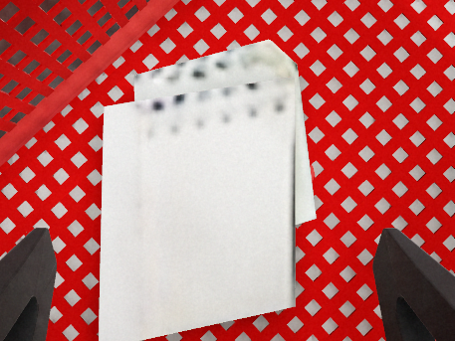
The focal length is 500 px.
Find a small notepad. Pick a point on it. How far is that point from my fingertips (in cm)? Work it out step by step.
Where the fingertips would meet: pixel (215, 244), depth ≈ 12.0 cm
Small notepad: pixel (178, 189), depth ≈ 15.6 cm
Ahead = object depth - fingertip depth = 15.6 - 12.0 = 3.6 cm
Right of the fingertips ≈ -1.0 cm
Down from the fingertips ≈ -0.8 cm
Distance = √(ahead² + right² + down²) = √(3.6² + (-1.0)² + (-0.8)²) = 3.8 cm
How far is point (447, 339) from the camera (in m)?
0.09
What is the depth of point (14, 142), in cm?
16.7
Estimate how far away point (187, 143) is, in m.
0.16
